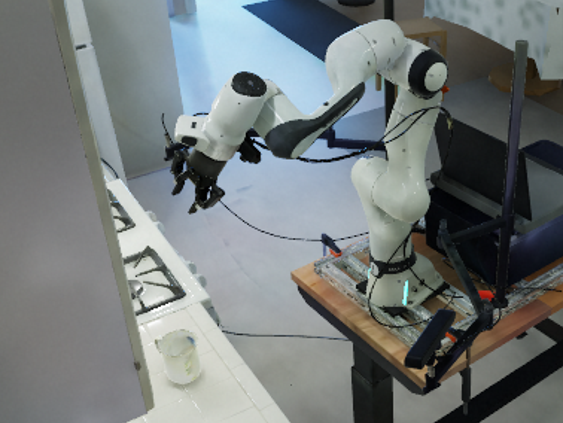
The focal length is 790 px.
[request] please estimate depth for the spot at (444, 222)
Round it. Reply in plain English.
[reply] 1.9 metres, roughly.
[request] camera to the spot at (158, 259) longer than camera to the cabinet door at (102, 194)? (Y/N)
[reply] Y.
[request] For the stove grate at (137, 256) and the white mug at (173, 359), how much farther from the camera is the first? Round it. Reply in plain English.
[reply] That's about 0.5 metres.
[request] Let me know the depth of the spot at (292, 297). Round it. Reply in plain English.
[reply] About 3.6 metres.
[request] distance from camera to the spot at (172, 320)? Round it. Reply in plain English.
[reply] Maybe 2.1 metres.
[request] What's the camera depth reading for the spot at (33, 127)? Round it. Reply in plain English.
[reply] 0.9 metres.
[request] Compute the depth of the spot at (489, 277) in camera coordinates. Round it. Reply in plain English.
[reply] About 2.2 metres from the camera.
